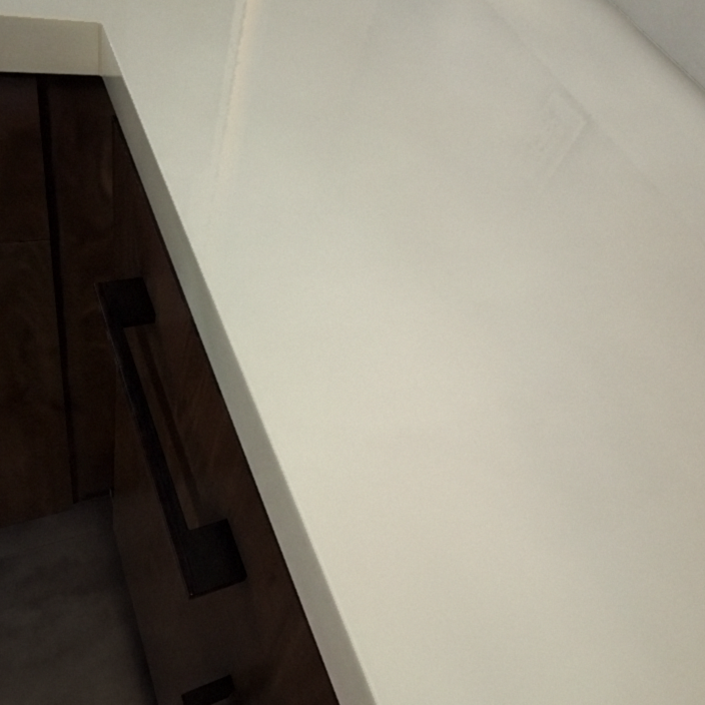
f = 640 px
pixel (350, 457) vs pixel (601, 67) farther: pixel (601, 67)
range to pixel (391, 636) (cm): 23.6
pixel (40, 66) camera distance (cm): 42.3
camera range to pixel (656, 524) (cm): 30.5
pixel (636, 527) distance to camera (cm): 30.0
